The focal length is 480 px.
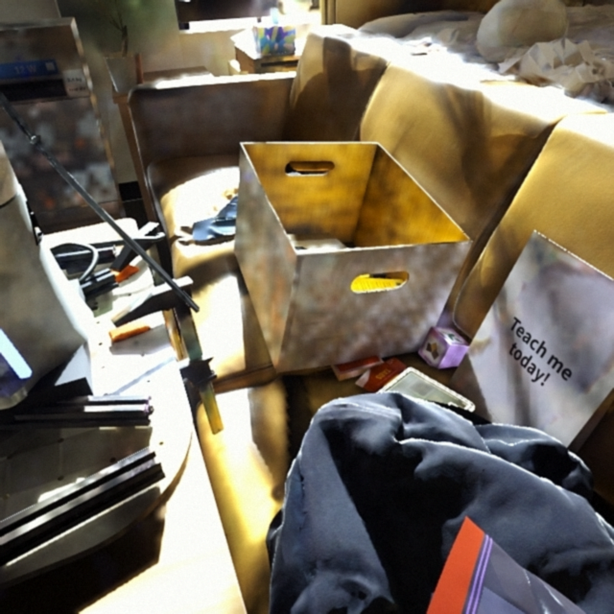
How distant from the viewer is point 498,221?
84.5 cm

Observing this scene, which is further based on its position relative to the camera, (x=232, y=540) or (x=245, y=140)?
(x=245, y=140)

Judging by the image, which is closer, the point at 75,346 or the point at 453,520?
the point at 75,346

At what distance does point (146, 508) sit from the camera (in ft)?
1.18

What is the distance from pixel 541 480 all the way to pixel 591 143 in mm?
481

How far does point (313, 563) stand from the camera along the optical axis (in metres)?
0.49

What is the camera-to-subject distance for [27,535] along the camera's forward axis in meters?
0.32

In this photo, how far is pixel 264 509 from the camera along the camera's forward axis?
64.8 centimetres

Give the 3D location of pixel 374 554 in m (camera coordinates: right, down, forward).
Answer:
(0.069, 0.253, 0.487)

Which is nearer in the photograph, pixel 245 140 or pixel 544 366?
pixel 544 366

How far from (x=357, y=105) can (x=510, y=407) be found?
0.92 meters

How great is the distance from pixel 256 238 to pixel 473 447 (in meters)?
0.54

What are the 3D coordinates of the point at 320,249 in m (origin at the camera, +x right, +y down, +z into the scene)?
(0.029, -0.119, 0.993)

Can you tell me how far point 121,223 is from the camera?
75.4cm

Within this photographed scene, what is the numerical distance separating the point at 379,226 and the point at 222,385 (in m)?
0.50

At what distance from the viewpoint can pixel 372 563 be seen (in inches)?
18.94

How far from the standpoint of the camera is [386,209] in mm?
1048
